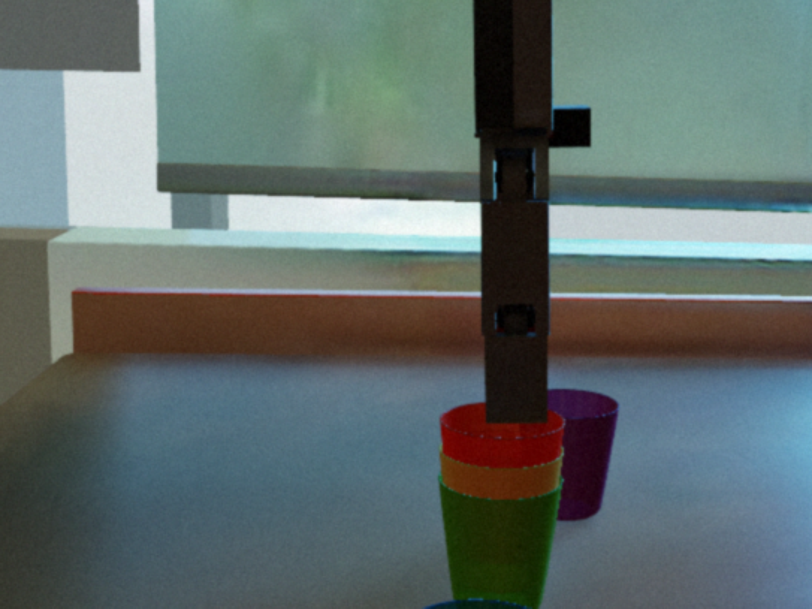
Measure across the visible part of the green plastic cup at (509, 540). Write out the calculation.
Real size ≈ 6.6 cm
Endpoints: (445, 538), (553, 542)
Size in pixels = sqrt((553 - 445)^2 + (542 - 538)^2) = 108 px
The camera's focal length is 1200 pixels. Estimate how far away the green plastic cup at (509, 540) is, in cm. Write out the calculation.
Depth = focal length * real size / size in pixels = 1200 * 6.6 / 108 = 73.3 cm
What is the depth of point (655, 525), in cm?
89.8
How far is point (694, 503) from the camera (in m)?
0.945
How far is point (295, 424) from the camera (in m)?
1.124
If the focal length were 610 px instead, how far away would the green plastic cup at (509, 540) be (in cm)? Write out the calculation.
Depth = focal length * real size / size in pixels = 610 * 6.6 / 108 = 37.3 cm
